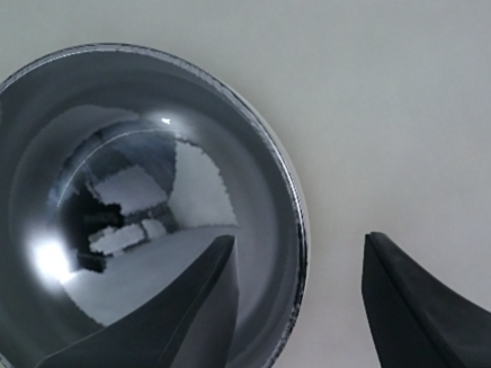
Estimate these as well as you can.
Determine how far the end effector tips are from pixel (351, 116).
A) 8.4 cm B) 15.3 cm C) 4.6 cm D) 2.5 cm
A

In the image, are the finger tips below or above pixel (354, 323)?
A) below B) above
B

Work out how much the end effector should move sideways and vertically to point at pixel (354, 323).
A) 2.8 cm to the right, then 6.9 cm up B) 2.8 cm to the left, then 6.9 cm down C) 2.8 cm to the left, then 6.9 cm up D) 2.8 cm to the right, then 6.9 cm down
D

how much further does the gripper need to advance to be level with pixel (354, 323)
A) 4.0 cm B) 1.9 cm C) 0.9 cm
A

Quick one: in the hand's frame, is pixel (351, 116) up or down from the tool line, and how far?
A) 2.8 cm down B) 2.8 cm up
B

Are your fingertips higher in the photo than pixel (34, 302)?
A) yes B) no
A

